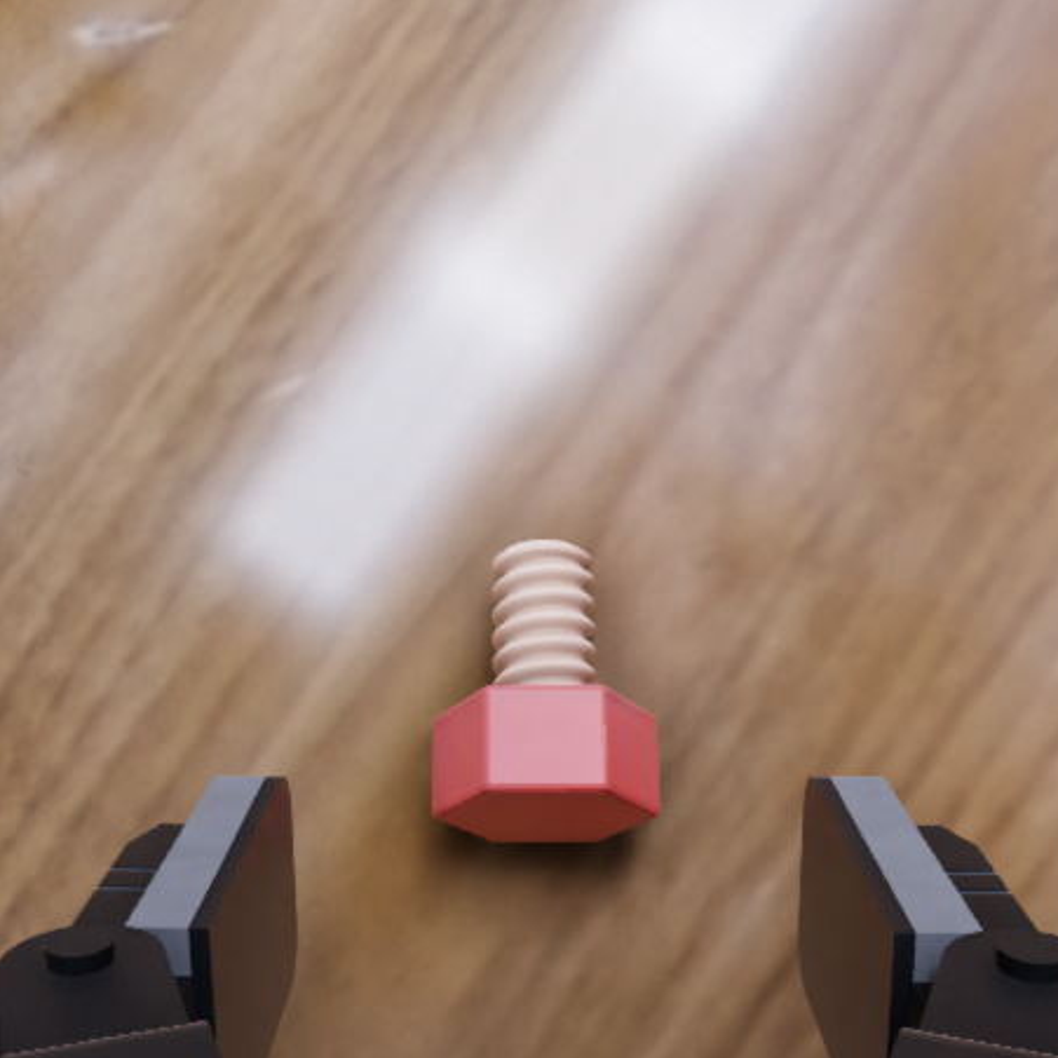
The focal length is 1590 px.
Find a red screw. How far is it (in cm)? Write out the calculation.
Position in the image: (526, 768)
Edge pixels: (546, 540), (546, 841)
Span in pixels = 841 − 540 = 301 px
Actual span ≈ 3.5 cm
Distance = focal length × actual span / span in pixels = 1590 × 3.5 / 301 = 18.5 cm
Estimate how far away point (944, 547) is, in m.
0.196
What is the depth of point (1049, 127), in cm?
20.2
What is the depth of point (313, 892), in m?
0.195
